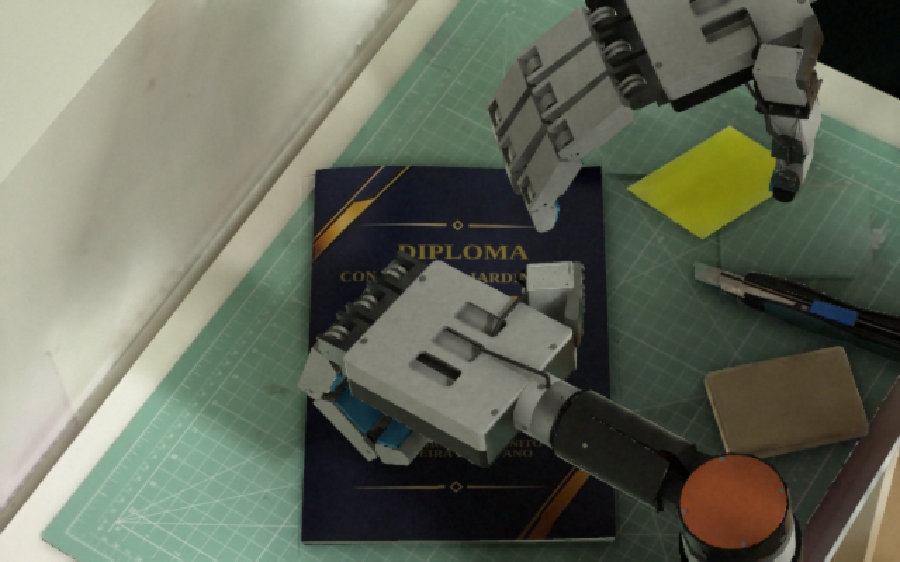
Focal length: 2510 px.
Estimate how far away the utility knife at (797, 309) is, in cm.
191.2
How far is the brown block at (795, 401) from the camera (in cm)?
183.0
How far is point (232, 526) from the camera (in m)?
1.785
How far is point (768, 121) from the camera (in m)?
1.708
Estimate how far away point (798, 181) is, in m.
1.762
